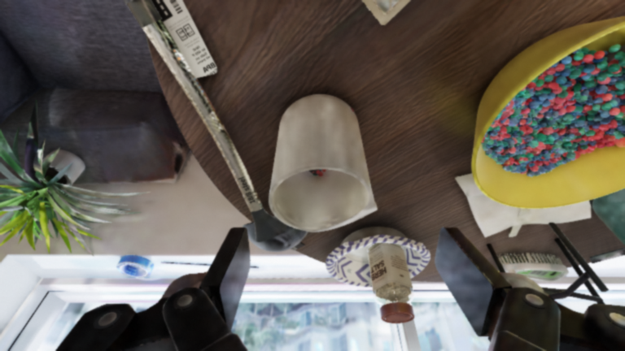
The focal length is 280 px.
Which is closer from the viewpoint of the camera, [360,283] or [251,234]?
[251,234]

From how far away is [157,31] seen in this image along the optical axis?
21.2 cm

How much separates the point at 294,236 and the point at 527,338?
261mm

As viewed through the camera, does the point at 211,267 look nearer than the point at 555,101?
Yes

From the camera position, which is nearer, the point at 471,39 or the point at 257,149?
the point at 471,39

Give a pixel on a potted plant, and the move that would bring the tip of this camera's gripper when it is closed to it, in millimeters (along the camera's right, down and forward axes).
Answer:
[55, 171], offset (-791, -38, 708)

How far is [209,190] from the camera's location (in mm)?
1035

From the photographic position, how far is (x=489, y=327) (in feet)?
0.303

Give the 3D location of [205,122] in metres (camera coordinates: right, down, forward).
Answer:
(-0.097, -0.048, 0.253)

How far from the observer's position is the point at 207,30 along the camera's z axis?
0.735 feet

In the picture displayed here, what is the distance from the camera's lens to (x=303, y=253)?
0.465m

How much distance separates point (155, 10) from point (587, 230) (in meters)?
0.597

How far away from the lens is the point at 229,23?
0.723 ft

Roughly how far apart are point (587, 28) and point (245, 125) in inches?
10.73

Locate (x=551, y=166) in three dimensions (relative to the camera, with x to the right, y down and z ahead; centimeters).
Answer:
(23.8, -0.9, 27.9)

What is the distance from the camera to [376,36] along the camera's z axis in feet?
0.742

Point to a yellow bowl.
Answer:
(609, 164)

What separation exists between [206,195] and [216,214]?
0.338 ft

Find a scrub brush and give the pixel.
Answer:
[549,268]

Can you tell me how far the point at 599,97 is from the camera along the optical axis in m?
0.240

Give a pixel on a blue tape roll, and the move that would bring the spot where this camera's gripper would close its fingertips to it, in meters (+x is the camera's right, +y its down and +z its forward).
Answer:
(147, 263), offset (-0.516, 0.243, 0.715)

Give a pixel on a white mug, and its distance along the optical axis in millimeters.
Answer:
(303, 144), 205 millimeters

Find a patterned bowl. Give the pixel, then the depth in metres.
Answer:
[353, 270], 0.460 metres
